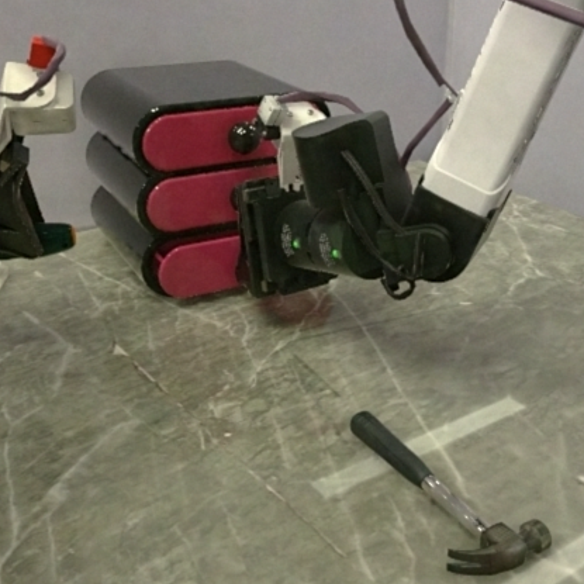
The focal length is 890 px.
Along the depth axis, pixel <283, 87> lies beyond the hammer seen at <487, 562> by 34.2 cm.
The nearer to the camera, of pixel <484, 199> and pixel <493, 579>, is pixel <493, 579>.
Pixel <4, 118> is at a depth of 63.0 cm.
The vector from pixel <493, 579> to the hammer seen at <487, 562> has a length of 1.1 cm.
